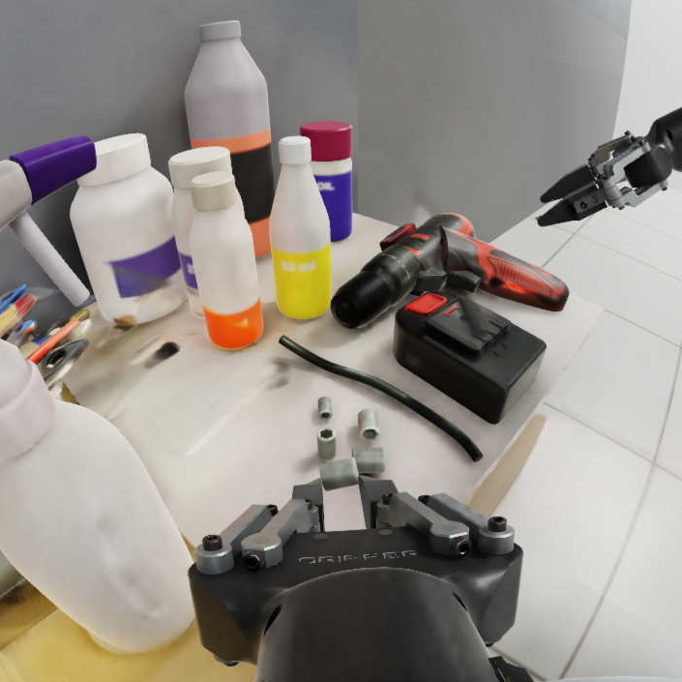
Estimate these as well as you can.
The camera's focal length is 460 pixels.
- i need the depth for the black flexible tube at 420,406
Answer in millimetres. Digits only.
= 308
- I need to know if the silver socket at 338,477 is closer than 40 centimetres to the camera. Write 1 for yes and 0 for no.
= 1
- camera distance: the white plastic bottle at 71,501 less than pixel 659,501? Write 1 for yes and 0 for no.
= 1
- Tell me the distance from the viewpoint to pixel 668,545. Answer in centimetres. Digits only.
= 50.3
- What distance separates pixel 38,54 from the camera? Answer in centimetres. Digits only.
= 28.9
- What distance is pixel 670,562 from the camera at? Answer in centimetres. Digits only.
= 48.1
